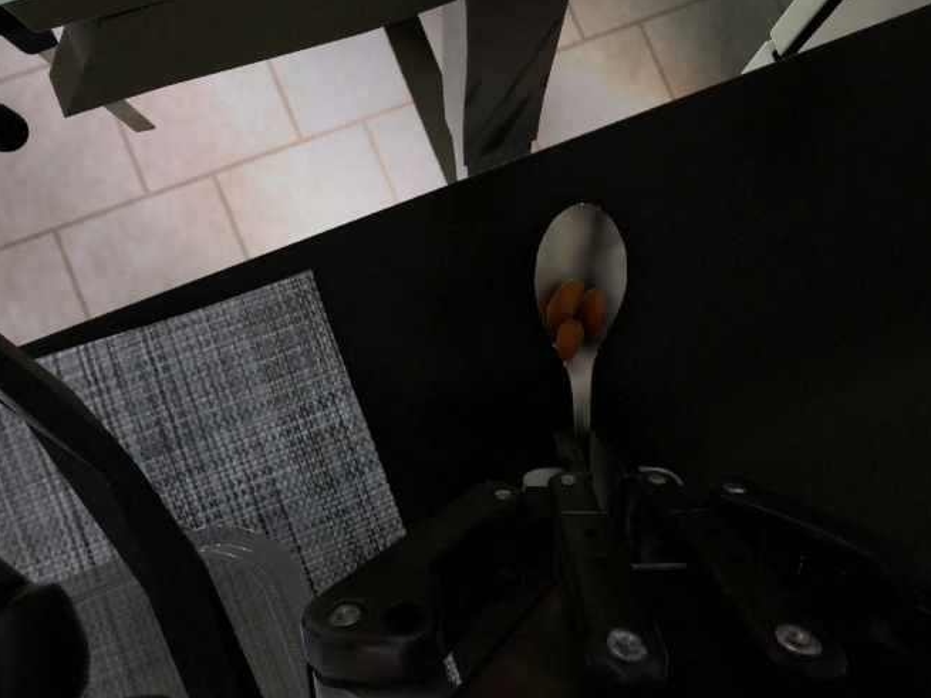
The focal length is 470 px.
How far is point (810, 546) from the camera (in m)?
0.105
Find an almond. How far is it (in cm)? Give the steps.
Pixel: (556, 313)
Endpoints: (552, 328), (576, 280)
Size in pixels = sqrt((576 - 552)^2 + (328 - 280)^2) = 54 px
Real size: about 1.9 cm
Depth = focal length * real size / size in pixels = 470 * 1.9 / 54 = 16.5 cm
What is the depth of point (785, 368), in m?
0.186
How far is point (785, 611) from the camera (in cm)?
7.5
